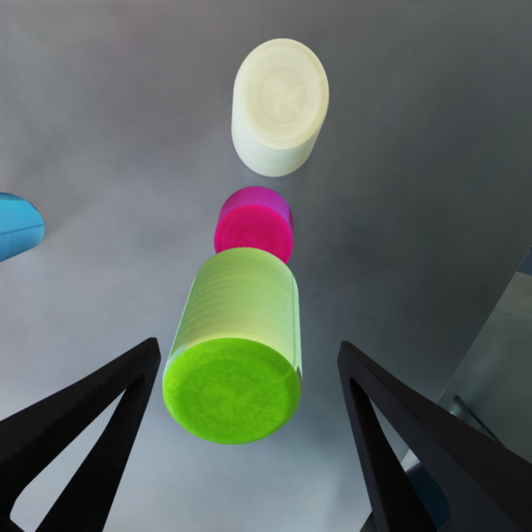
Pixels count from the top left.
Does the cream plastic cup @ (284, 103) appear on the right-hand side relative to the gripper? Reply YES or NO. YES
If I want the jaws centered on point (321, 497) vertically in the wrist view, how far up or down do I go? 42.8 cm down
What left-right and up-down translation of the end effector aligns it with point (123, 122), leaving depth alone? 11.5 cm to the left, 10.5 cm up
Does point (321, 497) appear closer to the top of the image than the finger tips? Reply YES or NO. NO
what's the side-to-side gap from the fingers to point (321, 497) 10.0 cm to the right
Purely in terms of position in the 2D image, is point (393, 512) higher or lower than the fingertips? lower
